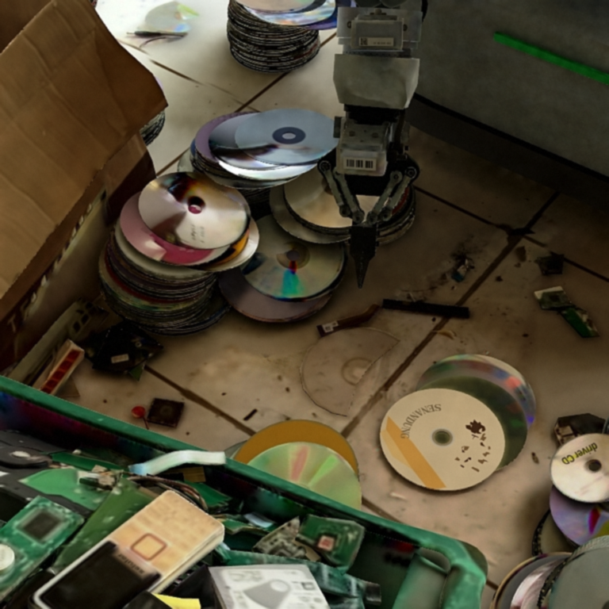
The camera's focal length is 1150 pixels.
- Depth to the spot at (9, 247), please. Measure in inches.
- 39.8 inches
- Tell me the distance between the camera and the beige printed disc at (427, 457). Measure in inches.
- 43.1 inches
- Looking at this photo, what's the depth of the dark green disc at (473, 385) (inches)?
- 45.5 inches
